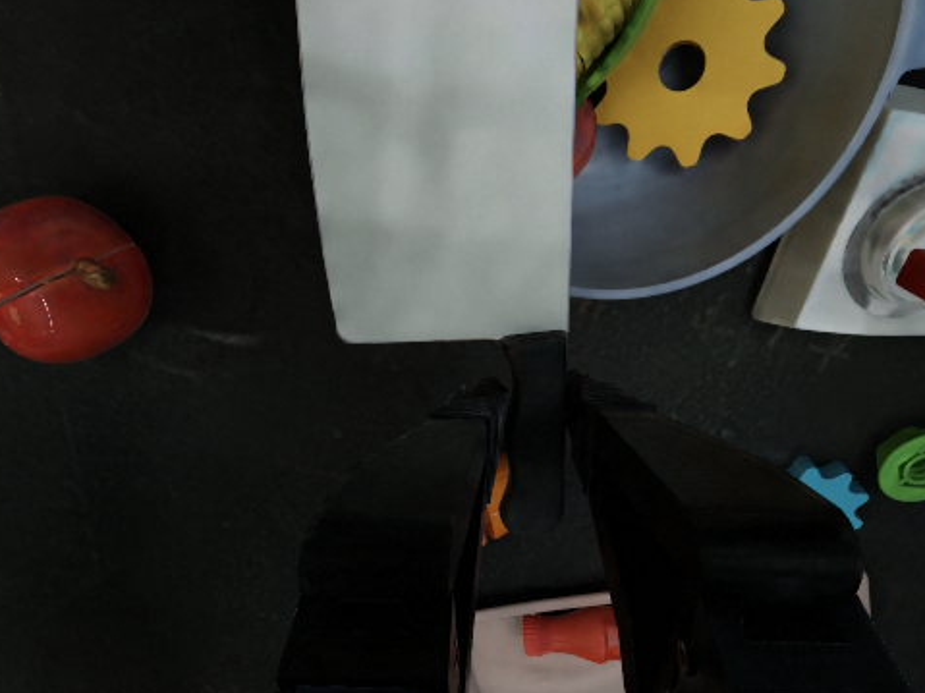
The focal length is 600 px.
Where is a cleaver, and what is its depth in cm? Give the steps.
Location: (441, 151)
Edges: (321, 240), (571, 240)
Apparent size = 571 − 321 = 250 px
Actual size ≈ 5.3 cm
Depth = focal length × actual size / apparent size = 600 × 5.3 / 250 = 12.7 cm
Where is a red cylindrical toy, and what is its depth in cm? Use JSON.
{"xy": [566, 634], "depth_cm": 29.5}
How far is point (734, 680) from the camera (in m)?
0.066
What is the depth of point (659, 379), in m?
0.245
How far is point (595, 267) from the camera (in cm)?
18.5
